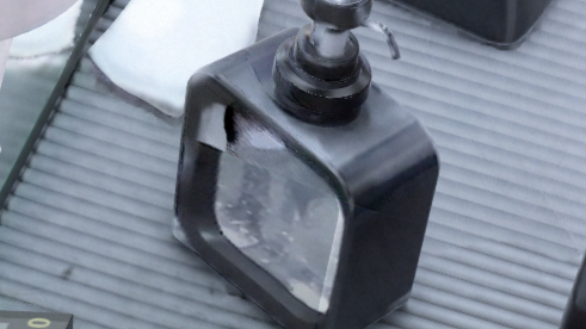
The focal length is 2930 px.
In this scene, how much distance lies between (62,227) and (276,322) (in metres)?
0.109

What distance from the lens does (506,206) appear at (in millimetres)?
1393

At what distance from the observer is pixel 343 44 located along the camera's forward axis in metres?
1.234

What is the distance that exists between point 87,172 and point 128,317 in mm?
94

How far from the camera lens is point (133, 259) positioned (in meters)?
1.329

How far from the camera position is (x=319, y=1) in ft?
3.971

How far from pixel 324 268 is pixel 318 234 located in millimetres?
17

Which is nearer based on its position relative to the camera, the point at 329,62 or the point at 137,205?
the point at 329,62

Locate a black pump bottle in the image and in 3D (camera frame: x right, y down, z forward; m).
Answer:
(349,200), at (0.024, 0.015, 1.235)

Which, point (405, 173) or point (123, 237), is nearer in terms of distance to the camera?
point (405, 173)

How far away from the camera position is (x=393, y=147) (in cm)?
125.1

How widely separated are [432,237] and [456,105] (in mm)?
97

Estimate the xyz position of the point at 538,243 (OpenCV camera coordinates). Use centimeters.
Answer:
(11.5, 3.7, 137.7)

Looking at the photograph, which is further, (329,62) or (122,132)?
(122,132)

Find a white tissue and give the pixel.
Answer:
(220, 8)

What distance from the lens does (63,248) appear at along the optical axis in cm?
132.8

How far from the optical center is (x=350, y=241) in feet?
4.098

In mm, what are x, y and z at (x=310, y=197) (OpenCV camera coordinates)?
(8, 14, 1250)

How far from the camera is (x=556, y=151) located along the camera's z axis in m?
1.427
